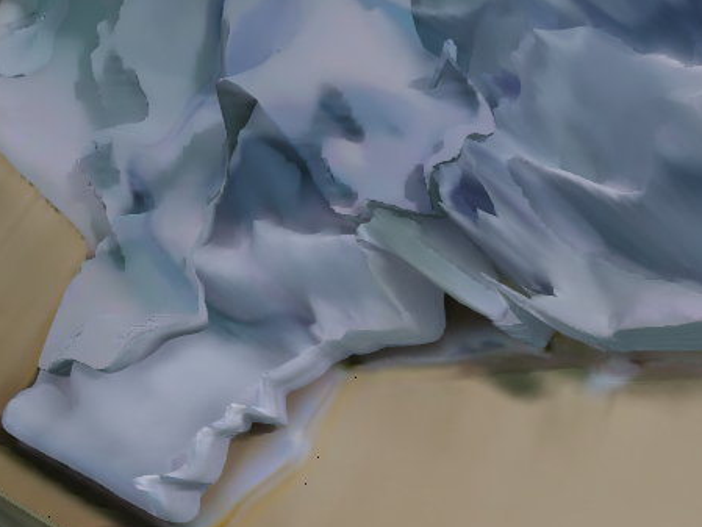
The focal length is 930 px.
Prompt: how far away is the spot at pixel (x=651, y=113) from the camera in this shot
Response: 258 mm from the camera.

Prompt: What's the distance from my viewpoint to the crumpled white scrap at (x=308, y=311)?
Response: Its depth is about 279 mm.

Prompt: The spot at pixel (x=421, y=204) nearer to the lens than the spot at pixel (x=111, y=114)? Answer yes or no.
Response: Yes

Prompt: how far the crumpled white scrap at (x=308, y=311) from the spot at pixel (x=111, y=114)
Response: Somewhere around 101 mm.

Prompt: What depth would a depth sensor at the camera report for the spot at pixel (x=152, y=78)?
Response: Approximately 297 mm.

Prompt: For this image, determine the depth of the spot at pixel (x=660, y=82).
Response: It's roughly 261 mm from the lens.

